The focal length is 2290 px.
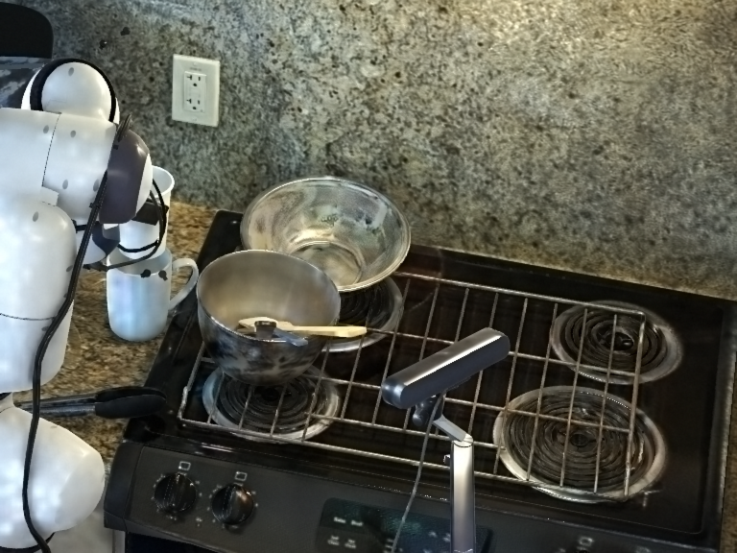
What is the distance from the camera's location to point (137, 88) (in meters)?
3.407

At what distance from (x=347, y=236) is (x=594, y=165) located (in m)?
0.377

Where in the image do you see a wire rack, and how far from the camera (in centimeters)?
[496,289], 334.0 centimeters

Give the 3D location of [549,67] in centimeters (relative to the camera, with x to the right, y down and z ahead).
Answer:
(25.7, -29.6, 325.3)

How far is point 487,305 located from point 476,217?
155 millimetres

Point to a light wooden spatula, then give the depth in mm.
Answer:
[323, 329], 3007 mm

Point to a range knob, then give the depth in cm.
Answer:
(226, 512), 297.3 cm

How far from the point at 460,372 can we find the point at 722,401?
765 millimetres

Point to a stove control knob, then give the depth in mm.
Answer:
[178, 500], 2986 mm

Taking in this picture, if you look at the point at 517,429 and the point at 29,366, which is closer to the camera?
the point at 29,366

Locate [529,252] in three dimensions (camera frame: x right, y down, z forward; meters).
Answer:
(0.242, -0.037, 3.450)

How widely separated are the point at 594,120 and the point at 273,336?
0.589 meters

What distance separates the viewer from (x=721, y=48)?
318.3 cm

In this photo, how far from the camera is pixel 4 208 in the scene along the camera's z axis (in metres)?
2.400

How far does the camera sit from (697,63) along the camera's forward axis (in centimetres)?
320.4

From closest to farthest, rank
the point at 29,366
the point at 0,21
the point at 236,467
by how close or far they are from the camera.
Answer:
the point at 29,366, the point at 236,467, the point at 0,21

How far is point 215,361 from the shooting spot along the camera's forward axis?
3.102 m

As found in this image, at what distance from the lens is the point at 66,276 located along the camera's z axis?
2.410 m

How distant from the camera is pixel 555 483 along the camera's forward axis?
310.6 centimetres

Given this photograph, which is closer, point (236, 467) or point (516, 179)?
point (236, 467)

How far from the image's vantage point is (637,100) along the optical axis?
3.257m
